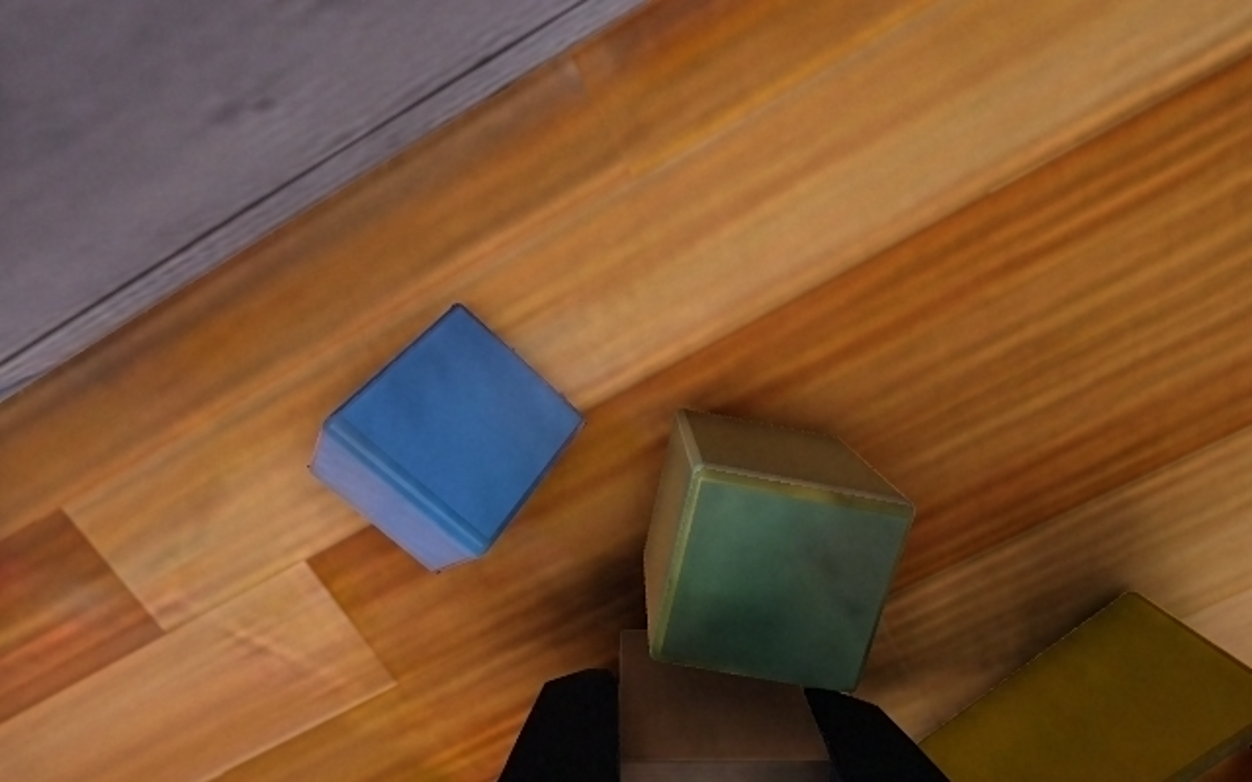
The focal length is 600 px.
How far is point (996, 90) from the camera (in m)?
0.093
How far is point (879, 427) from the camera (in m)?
0.105
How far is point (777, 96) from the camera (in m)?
0.093
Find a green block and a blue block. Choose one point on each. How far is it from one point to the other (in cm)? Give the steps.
Green block: at (789, 593), depth: about 7.9 cm
Blue block: at (464, 448), depth: about 9.1 cm
Gap in the image plane: about 4.9 cm
Depth gap = 9.1 - 7.9 = 1.2 cm
Distance = sqrt(gap in the image plane^2 + depth gap^2) = sqrt(4.9^2 + 1.2^2) = 5.0 cm
